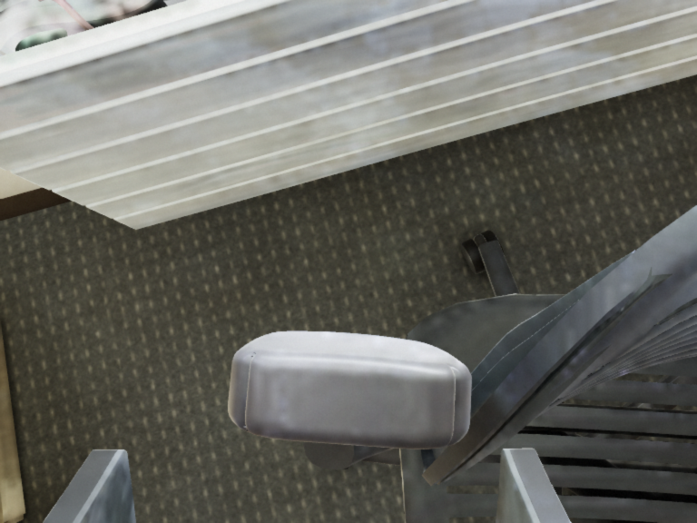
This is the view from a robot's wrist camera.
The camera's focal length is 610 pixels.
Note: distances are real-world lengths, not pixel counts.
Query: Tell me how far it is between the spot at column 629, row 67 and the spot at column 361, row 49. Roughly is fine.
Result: about 16 in
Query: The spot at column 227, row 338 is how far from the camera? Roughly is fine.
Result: about 40 in
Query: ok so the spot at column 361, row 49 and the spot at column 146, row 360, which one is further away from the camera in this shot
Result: the spot at column 146, row 360
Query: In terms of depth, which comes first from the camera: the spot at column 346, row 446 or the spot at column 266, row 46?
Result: the spot at column 346, row 446
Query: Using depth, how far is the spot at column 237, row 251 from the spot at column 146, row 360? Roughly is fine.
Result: about 9 in
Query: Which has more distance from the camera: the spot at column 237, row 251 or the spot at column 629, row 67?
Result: the spot at column 237, row 251
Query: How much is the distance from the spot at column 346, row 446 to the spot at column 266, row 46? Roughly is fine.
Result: about 13 in
